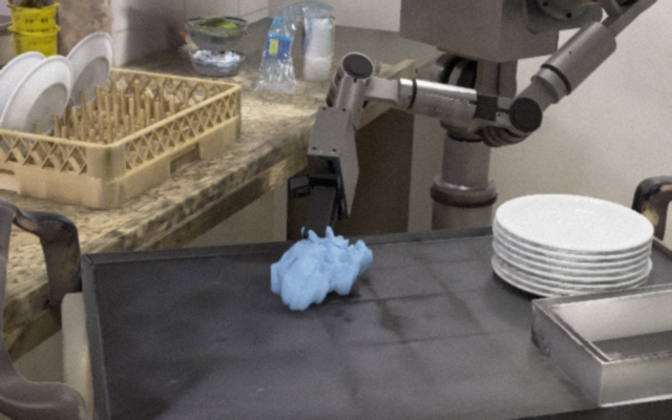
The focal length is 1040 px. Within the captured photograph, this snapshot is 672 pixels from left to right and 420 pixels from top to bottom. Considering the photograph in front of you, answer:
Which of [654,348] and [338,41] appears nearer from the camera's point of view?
[654,348]

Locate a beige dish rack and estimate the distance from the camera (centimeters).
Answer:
(140, 135), 175.1 centimeters

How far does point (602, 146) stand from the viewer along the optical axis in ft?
10.35

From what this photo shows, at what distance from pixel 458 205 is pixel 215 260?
2.851 feet

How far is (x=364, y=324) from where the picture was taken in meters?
1.26

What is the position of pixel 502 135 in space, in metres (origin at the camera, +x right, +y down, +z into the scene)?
(0.263, -0.117, 1.650)

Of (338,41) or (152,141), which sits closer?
(152,141)

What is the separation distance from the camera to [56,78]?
72.19 inches

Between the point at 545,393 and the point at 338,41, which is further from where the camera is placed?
the point at 338,41

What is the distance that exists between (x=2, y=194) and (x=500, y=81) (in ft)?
3.25

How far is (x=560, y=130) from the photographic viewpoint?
10.463 ft

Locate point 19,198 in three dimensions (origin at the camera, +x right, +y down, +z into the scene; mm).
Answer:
(-530, -18, 1749)

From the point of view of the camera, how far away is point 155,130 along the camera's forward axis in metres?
1.80

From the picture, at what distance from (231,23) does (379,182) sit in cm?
62.0

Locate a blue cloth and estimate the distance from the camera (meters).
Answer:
(300, 281), 1.294 meters

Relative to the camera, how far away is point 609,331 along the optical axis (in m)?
1.24

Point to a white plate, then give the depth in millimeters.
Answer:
(572, 230), 1374 millimeters

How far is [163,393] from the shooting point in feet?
3.59

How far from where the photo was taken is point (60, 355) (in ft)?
8.66

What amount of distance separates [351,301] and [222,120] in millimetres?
799
